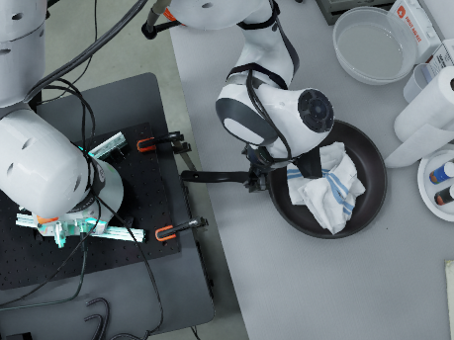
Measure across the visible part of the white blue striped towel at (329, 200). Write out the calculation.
Physical size ≈ 14.1 cm
Edges: (313, 214), (357, 179)
Size in pixels = √((357 − 313)² + (214 − 179)²) = 56 px
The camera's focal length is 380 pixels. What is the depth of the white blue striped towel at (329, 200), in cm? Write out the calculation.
Depth = focal length × physical size ÷ size in pixels = 380 × 14.1 ÷ 56 = 95.7 cm
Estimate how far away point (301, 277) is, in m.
0.912
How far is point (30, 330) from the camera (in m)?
0.709
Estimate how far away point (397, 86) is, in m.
1.090
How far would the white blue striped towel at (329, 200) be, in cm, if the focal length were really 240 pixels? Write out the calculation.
Depth = focal length × physical size ÷ size in pixels = 240 × 14.1 ÷ 56 = 60.4 cm
